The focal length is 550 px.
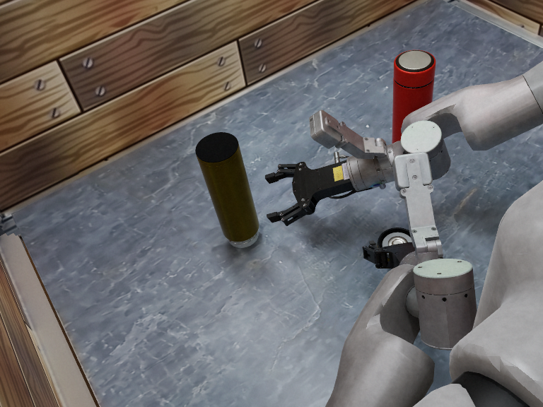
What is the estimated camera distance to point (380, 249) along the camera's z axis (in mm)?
780

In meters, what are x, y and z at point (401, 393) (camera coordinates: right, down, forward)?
(0.123, 0.178, 0.518)

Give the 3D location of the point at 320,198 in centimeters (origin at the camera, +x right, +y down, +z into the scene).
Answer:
(8.0, -0.9, 89.5)

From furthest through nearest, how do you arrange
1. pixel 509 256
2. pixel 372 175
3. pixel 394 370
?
pixel 372 175
pixel 394 370
pixel 509 256

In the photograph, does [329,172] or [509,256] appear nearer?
[509,256]

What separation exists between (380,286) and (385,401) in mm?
132

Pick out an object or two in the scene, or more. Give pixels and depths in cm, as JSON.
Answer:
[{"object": "olive-yellow thermos", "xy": [221, 154], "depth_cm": 80.8}, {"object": "red thermos lid", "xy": [406, 63], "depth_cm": 88.2}]

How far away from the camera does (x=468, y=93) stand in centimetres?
79.5

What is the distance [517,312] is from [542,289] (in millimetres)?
21

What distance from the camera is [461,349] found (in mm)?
321

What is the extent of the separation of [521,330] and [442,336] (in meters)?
0.27

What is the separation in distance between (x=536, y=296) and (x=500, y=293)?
0.04 metres

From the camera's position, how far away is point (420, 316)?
1.893ft

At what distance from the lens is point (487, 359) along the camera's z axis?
0.30m

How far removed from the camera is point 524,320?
30.7 centimetres

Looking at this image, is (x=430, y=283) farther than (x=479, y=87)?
No

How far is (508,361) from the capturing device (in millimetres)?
289

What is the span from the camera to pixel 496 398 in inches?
11.50
